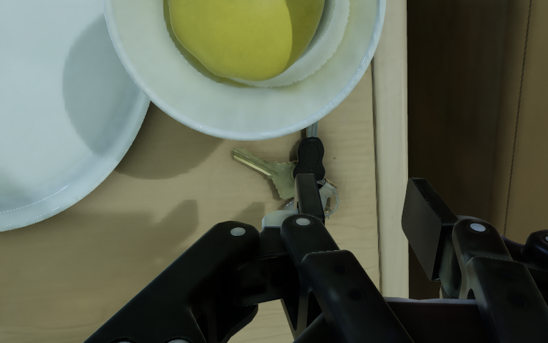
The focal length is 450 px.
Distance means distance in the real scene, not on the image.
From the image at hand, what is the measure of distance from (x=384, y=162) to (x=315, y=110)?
122 mm

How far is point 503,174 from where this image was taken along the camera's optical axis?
32.4cm

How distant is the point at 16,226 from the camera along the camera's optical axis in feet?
0.88

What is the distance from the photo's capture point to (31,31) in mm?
237

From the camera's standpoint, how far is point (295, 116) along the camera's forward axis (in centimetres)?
16.7

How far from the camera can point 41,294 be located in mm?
317

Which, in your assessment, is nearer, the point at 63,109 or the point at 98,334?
the point at 98,334

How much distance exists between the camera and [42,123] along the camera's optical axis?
0.26m

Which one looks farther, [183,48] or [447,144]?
[447,144]

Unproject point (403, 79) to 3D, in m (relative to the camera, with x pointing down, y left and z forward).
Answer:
(-0.051, -0.072, 0.249)

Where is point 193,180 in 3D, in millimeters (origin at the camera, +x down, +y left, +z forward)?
(6, 50, 279)

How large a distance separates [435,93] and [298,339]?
404 mm

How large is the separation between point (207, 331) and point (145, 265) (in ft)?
0.70

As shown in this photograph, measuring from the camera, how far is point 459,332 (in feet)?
0.29

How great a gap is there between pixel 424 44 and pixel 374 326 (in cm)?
43.9

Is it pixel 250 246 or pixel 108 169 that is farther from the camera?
pixel 108 169

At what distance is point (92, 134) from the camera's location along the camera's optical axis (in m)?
0.26

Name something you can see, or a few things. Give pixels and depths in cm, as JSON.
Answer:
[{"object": "keys", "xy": [310, 143], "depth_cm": 25.9}]
